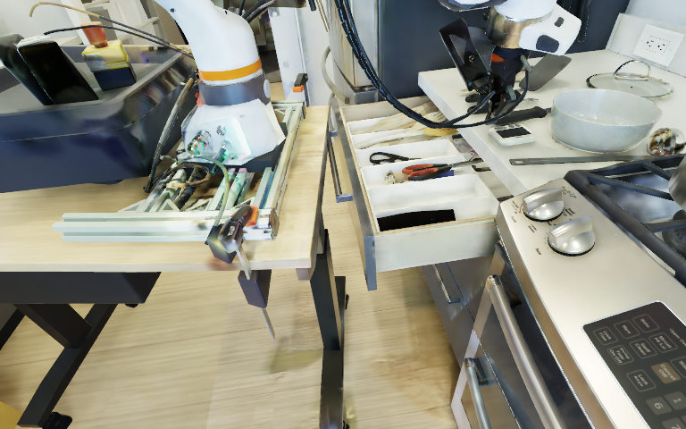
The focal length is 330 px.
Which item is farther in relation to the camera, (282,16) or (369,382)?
(282,16)

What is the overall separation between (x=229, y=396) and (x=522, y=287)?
1.167 m

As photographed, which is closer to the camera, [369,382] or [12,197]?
[12,197]

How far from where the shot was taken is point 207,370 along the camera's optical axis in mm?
1315

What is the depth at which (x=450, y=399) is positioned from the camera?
1.163 meters

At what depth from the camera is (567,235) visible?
439 mm

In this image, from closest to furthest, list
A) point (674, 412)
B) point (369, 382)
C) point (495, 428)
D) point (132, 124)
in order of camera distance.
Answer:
point (674, 412), point (132, 124), point (495, 428), point (369, 382)

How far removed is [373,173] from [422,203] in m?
0.155

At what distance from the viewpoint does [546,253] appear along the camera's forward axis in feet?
1.521

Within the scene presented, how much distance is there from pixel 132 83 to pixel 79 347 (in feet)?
3.717

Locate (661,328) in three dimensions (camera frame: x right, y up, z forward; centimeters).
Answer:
(33.8, -12.1, 35.3)

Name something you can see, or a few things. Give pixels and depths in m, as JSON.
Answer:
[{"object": "grey bowl", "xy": [591, 117], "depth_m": 0.729}, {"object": "oven door", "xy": [490, 407], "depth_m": 0.779}, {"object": "glass pot lid", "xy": [646, 88], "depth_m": 0.800}, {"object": "open kitchen drawer", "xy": [380, 257], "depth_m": 0.657}, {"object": "metal ladle", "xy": [662, 140], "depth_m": 0.615}]

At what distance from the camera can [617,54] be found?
1.053m

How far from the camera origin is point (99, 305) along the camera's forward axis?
55.53 inches

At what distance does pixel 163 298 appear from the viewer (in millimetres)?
1608

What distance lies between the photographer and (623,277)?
0.401m

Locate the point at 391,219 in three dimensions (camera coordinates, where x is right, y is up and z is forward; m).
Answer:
(0.107, -0.011, 0.731)

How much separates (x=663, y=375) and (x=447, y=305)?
2.838 feet
